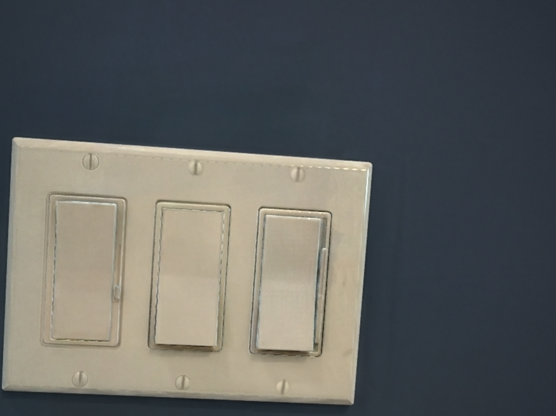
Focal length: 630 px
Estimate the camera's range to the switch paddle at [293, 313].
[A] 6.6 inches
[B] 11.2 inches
B
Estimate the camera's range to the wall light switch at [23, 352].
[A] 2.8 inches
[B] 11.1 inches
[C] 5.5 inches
B
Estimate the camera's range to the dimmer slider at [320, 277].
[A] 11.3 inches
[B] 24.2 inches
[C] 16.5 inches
A
